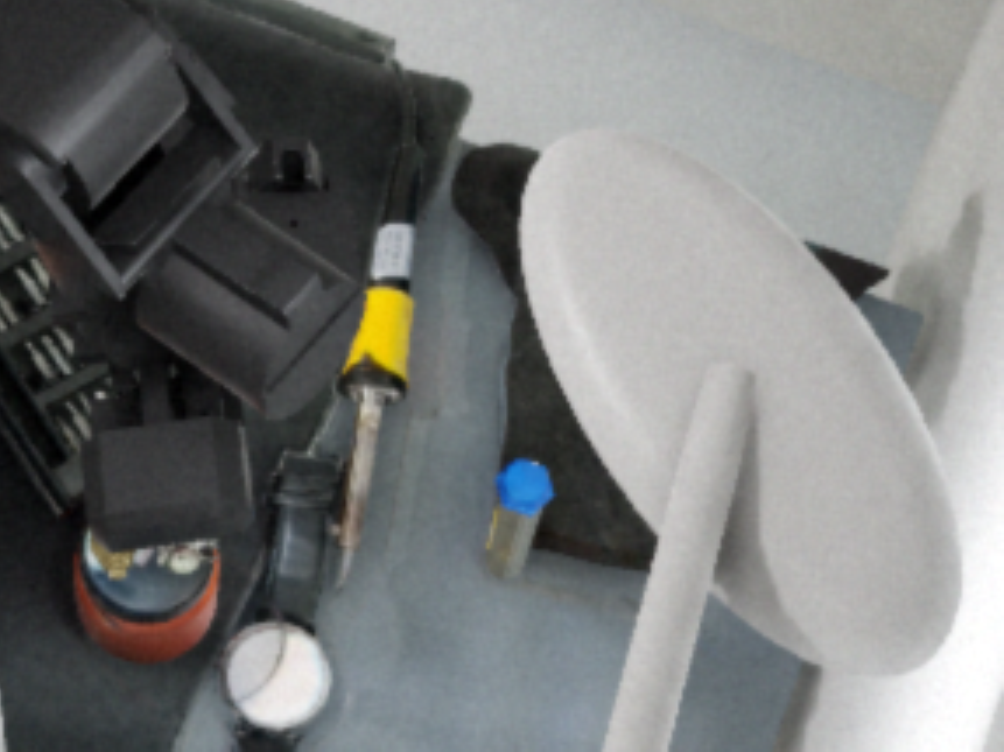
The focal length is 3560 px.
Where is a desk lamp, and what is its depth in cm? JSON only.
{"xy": [708, 334], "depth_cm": 86.9}
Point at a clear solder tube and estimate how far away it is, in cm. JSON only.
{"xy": [512, 557], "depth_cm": 152.9}
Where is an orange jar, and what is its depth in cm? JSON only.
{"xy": [99, 631], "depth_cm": 151.7}
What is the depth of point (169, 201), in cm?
124.3
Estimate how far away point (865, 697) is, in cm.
122.8
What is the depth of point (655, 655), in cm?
81.7
